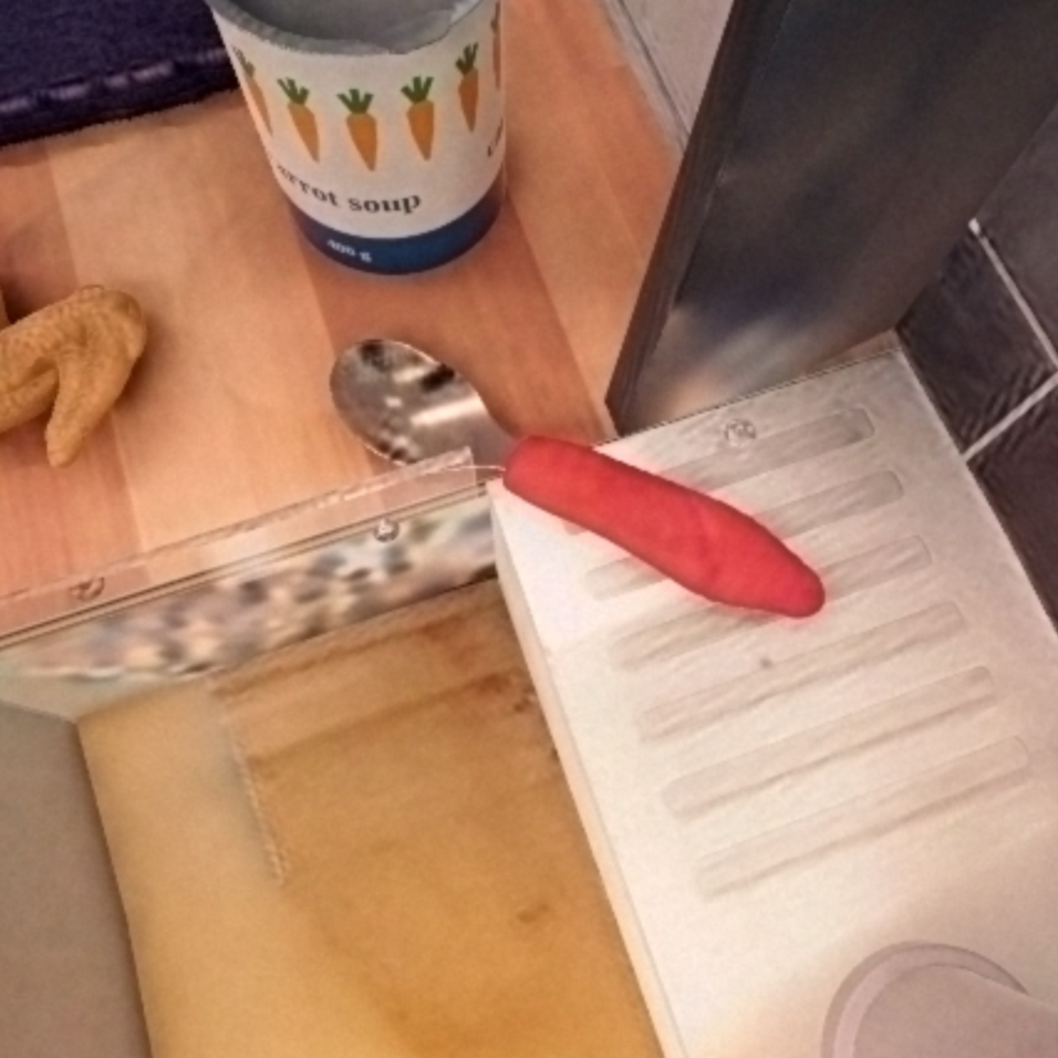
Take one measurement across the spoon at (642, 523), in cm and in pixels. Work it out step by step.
True size ≈ 13.2 cm
Opposite edges: (332, 369), (817, 611)
Size in the image = √((817 - 332)² + (611 - 369)²) = 542 px
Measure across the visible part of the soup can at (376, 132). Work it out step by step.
True size ≈ 5.8 cm
Opposite edges: (265, 147), (505, 116)
Size in the image = √((505 - 265)² + (147 - 116)²) = 242 px
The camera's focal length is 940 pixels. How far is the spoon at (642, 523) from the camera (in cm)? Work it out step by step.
Depth = focal length × true size / size in the image = 940 × 13.2 / 542 = 22.9 cm
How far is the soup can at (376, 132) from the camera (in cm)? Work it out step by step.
Depth = focal length × true size / size in the image = 940 × 5.8 / 242 = 22.5 cm
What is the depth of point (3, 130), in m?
0.255
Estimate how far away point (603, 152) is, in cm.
27.0
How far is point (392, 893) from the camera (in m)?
0.302
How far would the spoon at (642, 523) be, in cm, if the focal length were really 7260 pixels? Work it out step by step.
Depth = focal length × true size / size in the image = 7260 × 13.2 / 542 = 176.8 cm
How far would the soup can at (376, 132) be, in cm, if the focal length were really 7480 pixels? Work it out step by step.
Depth = focal length × true size / size in the image = 7480 × 5.8 / 242 = 179.3 cm
